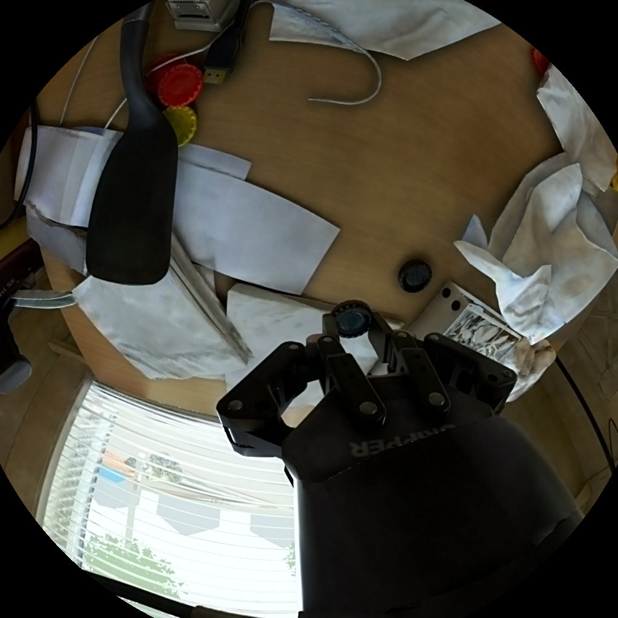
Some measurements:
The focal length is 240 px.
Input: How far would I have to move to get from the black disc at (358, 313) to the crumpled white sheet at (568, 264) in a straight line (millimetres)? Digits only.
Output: 232
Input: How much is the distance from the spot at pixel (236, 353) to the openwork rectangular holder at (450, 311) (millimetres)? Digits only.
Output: 201
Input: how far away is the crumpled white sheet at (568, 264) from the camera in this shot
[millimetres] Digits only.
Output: 133
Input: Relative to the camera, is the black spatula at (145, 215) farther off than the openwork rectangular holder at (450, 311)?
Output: No
